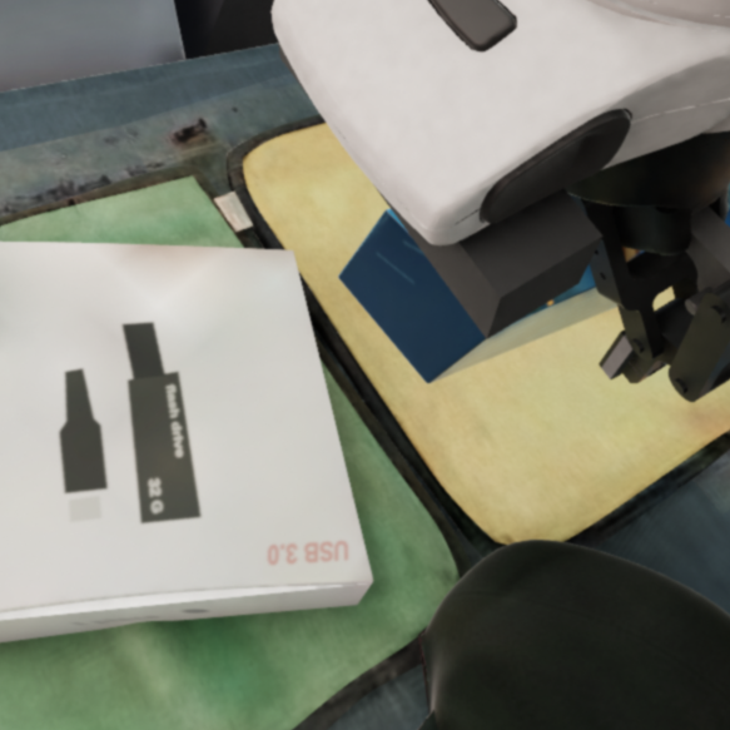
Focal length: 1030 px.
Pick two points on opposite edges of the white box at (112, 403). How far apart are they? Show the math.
Actual span ≈ 17.3 cm
Edge pixels: (112, 243), (112, 627)
Span in pixels = 627 − 243 = 384 px
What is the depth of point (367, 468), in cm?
50.3
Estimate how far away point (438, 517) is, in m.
0.50
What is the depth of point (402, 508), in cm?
49.7
